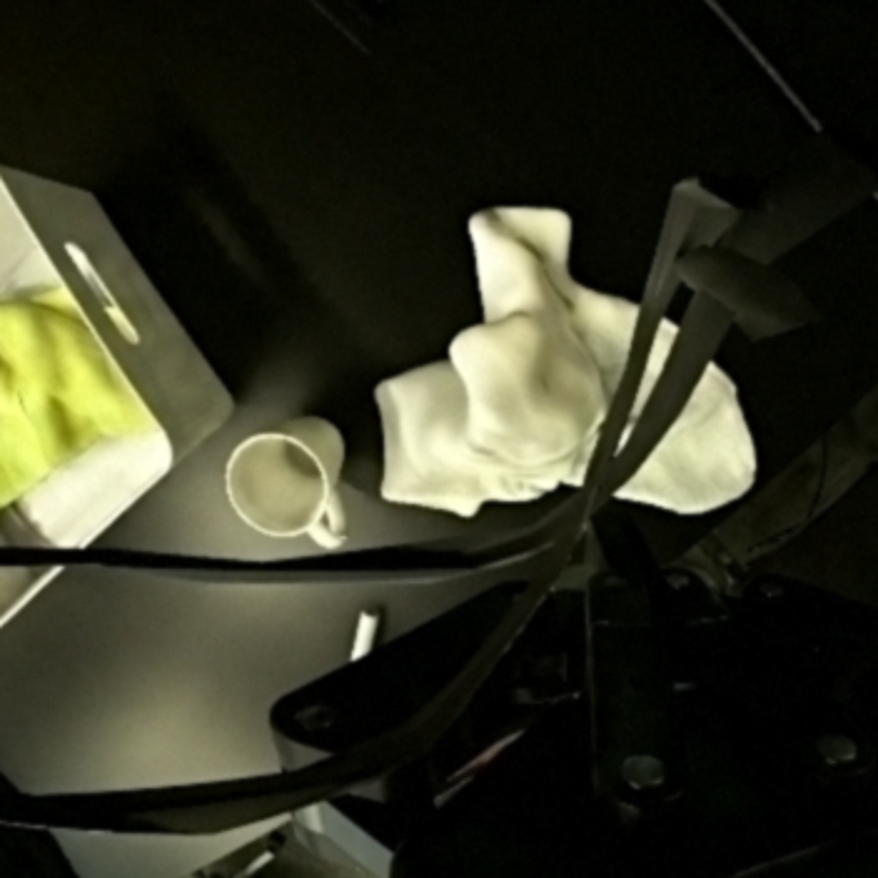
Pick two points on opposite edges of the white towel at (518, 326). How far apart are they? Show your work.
Real size ≈ 27.1 cm
Edges: (451, 511), (561, 212)
Size in the image = √((561 - 451)² + (511 - 212)²) = 319 px
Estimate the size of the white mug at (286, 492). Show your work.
Real size ≈ 8.6 cm
Edges: (283, 424), (289, 535)
Size in the image = √((289 - 283)² + (535 - 424)²) = 111 px
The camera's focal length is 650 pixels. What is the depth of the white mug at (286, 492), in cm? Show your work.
Distance = focal length · real size / size in the image = 650 · 8.6 / 111 = 50.4 cm
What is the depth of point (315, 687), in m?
0.09
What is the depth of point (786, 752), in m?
0.07
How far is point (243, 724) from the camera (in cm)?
66.6
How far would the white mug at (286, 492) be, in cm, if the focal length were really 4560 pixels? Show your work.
Distance = focal length · real size / size in the image = 4560 · 8.6 / 111 = 353.3 cm
